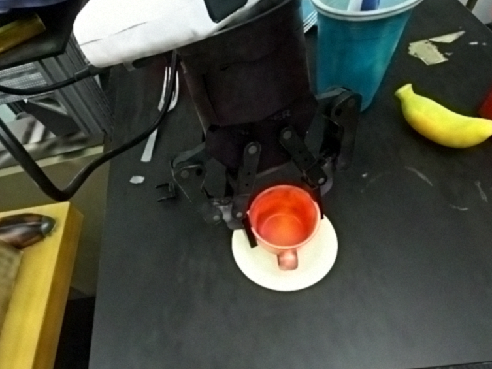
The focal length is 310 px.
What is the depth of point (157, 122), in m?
0.215
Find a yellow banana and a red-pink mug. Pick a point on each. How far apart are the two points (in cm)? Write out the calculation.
Yellow banana: pixel (417, 112), depth ≈ 30.8 cm
Red-pink mug: pixel (276, 208), depth ≈ 29.8 cm
Offset across the image ≈ 17.5 cm
Depth offset = 30.8 - 29.8 = 1.0 cm
Total distance = sqrt(offset across the image^2 + depth offset^2) = sqrt(17.5^2 + 1.0^2) = 17.5 cm
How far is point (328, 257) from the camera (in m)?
0.273
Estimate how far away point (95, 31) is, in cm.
12.2
